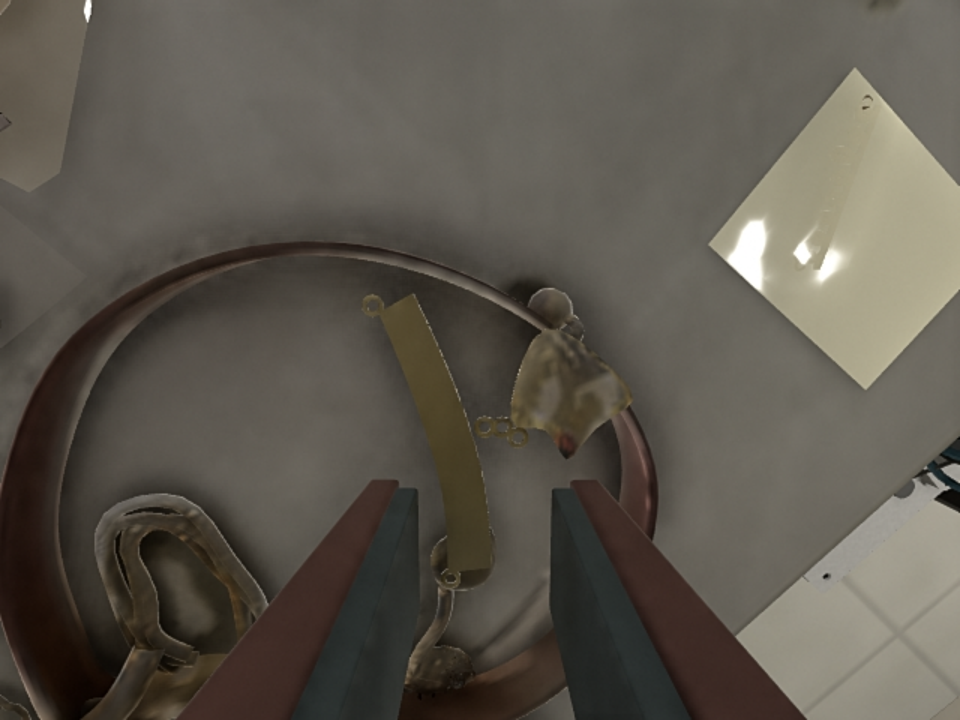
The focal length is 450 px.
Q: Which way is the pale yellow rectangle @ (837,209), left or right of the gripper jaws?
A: right
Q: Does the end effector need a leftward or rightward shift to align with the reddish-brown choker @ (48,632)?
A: left
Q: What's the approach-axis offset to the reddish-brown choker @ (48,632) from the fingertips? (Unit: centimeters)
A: 1.6
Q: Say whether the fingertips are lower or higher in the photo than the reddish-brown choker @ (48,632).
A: Higher
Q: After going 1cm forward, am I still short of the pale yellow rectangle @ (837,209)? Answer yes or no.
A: Yes
